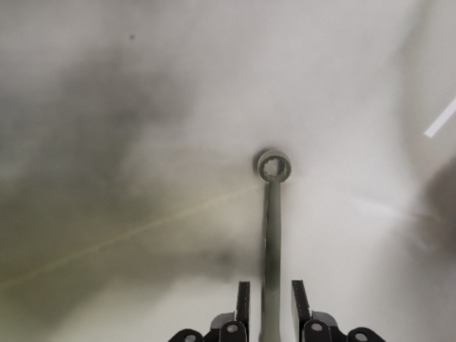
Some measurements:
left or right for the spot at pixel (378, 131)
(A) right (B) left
A

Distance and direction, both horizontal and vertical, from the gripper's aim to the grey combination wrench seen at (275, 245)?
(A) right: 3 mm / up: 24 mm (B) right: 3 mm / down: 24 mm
A

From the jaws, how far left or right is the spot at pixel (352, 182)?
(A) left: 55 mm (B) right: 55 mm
B

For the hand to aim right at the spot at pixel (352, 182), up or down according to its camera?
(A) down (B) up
B

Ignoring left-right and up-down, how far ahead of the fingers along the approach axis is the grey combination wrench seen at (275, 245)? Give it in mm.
19 mm

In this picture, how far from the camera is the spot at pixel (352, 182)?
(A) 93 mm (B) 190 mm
B

